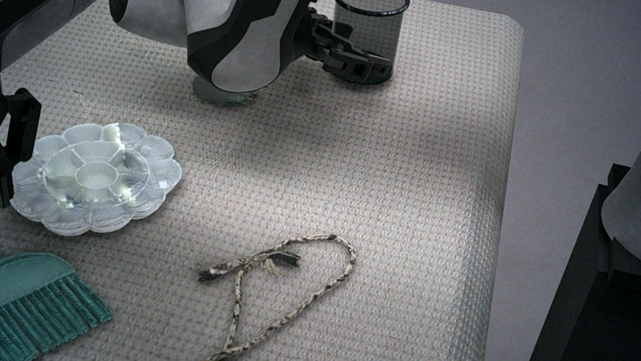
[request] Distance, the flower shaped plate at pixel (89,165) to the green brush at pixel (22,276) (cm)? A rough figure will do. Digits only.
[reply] 16
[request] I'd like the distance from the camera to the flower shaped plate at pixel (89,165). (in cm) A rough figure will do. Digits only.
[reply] 96
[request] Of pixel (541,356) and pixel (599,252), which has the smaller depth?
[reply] pixel (599,252)
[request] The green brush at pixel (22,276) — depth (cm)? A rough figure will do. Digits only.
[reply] 84
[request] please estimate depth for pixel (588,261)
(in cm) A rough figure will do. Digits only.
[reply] 100
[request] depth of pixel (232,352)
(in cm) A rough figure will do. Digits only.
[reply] 80
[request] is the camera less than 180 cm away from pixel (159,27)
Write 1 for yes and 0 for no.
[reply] 1
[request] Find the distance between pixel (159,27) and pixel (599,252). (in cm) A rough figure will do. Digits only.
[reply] 50
